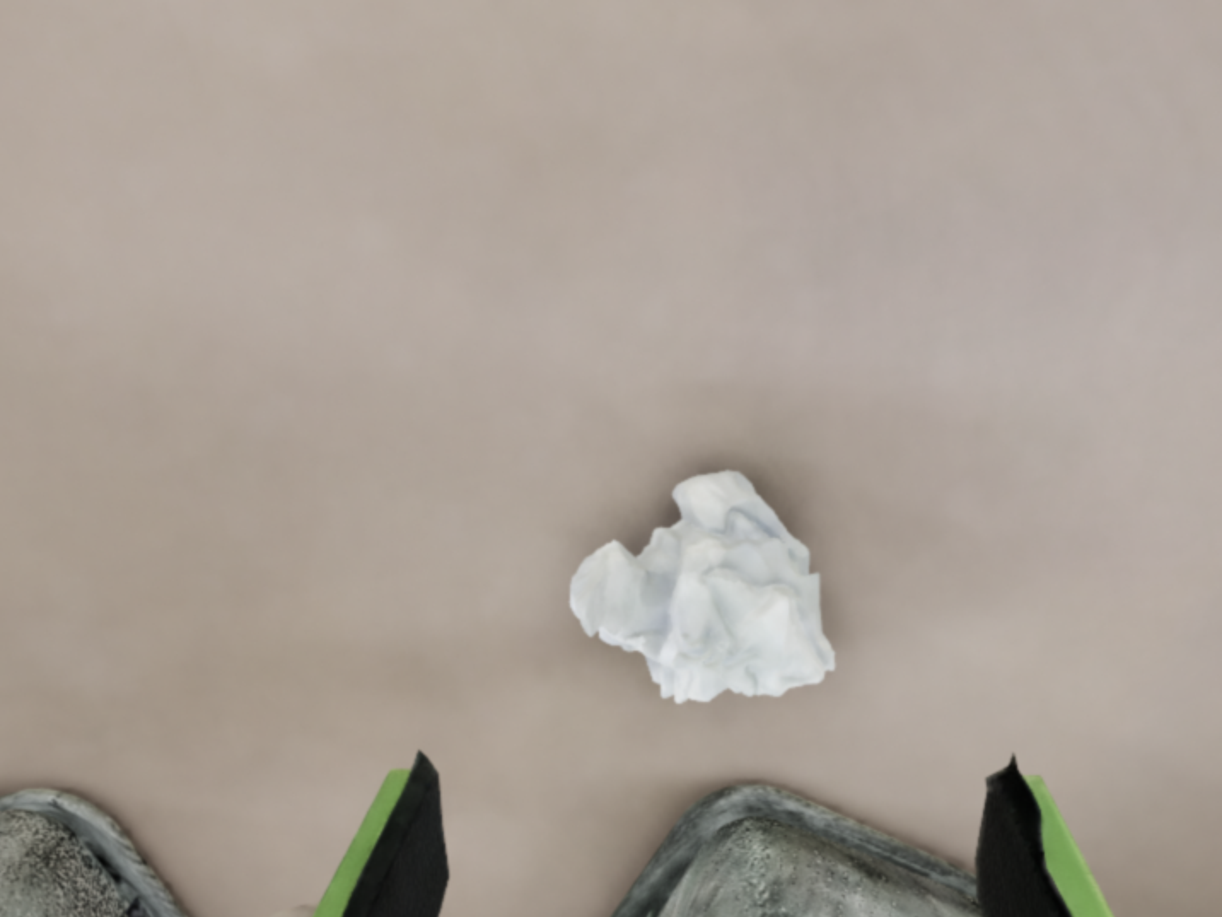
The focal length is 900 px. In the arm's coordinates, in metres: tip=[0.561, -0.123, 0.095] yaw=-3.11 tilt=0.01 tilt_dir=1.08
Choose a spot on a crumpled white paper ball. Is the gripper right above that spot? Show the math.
Crumpled white paper ball: at (690, 613)
Going straight down, the gripper lands at: (712, 637)
Offset right in the image ≈ -0.005 m
Offset up in the image ≈ 0.005 m
Image right, in the arm's axes = (cos(yaw), sin(yaw)) = (cos(-3.11), sin(-3.11)) = (-1.000, -0.032)
Image up, in the arm's axes = (-sin(yaw), cos(yaw)) = (0.032, -1.000)
Move = offset right × image right + offset up × image up = -0.005 × (-1.000, -0.032) + 0.005 × (0.032, -1.000) = (0.005, -0.005) m
Target = tip + move = (0.561, -0.123) + (0.005, -0.005) = (0.566, -0.128) m
Length of the move = √(0.005² + (-0.005)²) = 0.007 m
Lined up (within 0.02 m)? 0.007 < 0.02, so yes
